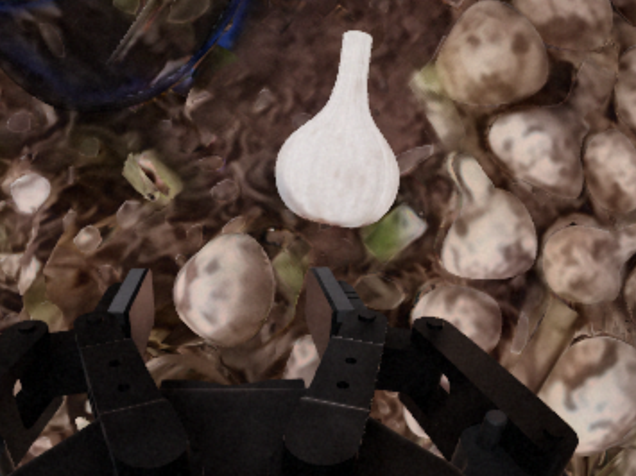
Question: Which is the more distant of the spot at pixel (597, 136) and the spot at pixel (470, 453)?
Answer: The spot at pixel (597, 136), it's more distant.

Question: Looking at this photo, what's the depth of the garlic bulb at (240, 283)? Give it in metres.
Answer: It's about 0.151 metres away.

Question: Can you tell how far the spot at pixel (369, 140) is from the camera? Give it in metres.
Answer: I'd estimate 0.154 metres.

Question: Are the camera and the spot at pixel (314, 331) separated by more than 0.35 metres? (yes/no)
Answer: No.

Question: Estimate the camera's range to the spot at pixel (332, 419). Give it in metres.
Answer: The spot at pixel (332, 419) sits about 0.067 metres away.

